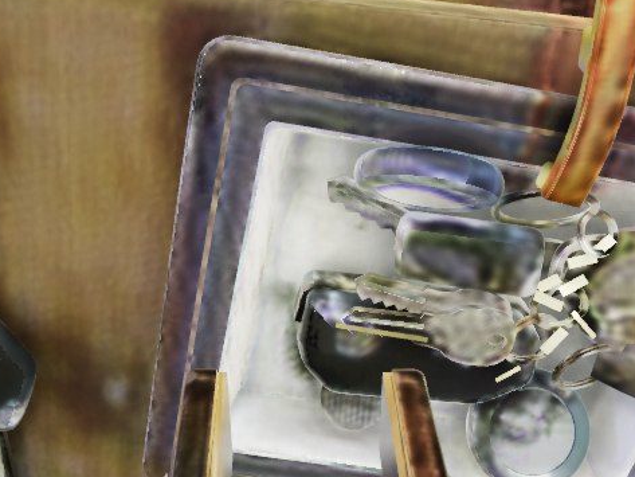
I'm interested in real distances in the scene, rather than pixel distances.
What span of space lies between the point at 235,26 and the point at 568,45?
8.5 cm

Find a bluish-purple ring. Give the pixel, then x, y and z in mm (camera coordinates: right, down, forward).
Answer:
(387,169), at (16, -16, 188)

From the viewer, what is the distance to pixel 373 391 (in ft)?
0.774

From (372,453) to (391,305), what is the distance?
5.3 cm

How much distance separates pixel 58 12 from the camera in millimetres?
197

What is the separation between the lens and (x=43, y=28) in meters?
0.199

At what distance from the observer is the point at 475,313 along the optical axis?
0.703ft

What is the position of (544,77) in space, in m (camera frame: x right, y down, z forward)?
(0.059, -0.042, 0.210)

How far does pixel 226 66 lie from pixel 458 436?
0.145 metres

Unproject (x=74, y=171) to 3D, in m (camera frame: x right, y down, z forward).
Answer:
(-0.068, -0.019, 0.219)

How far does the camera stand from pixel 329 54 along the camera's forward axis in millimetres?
179

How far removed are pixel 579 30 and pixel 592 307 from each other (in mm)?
76

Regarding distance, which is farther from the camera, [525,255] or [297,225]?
[297,225]

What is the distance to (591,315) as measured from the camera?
228 mm

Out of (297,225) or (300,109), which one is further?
(297,225)

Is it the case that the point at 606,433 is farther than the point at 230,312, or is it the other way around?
the point at 606,433

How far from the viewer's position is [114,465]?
277mm

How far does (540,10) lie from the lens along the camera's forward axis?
537 millimetres
